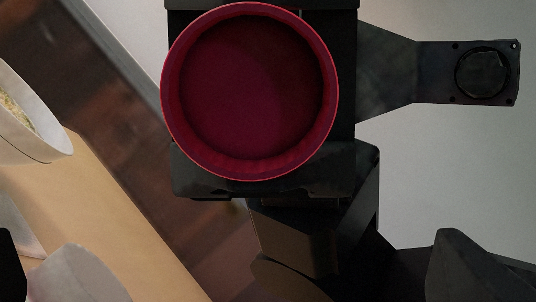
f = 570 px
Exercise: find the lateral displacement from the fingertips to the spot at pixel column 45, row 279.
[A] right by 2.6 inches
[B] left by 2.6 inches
B

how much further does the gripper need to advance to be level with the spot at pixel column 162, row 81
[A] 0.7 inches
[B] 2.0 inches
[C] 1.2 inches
B

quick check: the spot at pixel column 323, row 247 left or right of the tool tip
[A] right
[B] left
A

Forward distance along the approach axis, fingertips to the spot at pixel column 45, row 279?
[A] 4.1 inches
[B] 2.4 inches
B

